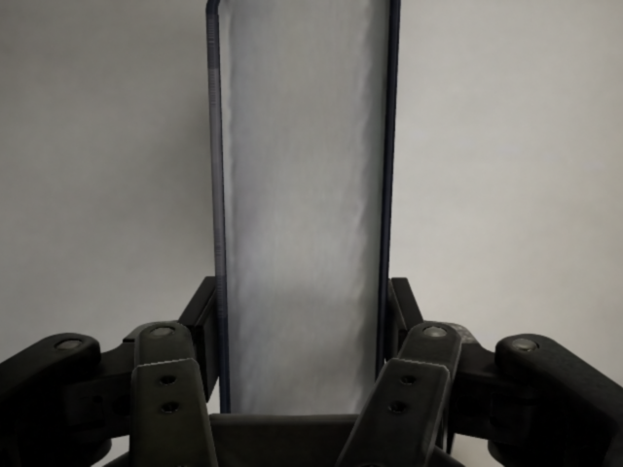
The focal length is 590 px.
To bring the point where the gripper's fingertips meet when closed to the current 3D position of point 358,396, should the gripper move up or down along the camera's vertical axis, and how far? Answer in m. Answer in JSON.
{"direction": "down", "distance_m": 0.023}

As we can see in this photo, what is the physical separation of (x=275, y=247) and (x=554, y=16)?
32.2cm

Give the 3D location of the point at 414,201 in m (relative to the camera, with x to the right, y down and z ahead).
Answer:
(0.073, -0.022, 0.415)

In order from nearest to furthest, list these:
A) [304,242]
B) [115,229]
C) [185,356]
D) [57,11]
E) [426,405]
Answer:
[426,405] < [185,356] < [304,242] < [57,11] < [115,229]

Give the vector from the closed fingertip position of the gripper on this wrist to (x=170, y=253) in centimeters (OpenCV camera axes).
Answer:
(-9.8, -0.8, 24.3)

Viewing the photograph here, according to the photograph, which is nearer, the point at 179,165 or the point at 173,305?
the point at 179,165

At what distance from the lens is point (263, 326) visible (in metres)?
0.155

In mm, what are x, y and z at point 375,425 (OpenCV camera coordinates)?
(10, 29, 89)

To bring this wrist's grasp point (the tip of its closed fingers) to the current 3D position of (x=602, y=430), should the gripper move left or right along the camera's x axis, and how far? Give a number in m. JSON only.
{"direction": "right", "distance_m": 0.050}

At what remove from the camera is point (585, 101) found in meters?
0.398

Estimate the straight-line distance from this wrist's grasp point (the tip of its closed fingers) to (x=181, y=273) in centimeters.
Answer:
26.4

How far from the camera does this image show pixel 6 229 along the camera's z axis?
0.415m

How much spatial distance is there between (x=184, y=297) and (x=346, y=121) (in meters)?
0.318

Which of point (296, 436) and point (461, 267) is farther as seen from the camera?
point (461, 267)

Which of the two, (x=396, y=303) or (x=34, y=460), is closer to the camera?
(x=34, y=460)

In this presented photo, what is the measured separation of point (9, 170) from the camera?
1.326 ft

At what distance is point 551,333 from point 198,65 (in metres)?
0.323

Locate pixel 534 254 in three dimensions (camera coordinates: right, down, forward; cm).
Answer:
(16.4, 1.5, 42.8)

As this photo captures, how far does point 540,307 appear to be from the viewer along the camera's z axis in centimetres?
44.1

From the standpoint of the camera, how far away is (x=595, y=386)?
0.349 ft

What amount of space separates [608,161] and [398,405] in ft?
1.244

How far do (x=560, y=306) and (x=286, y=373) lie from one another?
0.343 meters

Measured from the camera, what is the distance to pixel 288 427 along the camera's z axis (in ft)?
0.327

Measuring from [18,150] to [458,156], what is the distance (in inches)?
11.69

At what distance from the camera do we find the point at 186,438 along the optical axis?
3.42 inches

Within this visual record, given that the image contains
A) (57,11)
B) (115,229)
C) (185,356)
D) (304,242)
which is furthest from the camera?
(115,229)

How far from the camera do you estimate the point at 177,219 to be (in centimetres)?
41.6
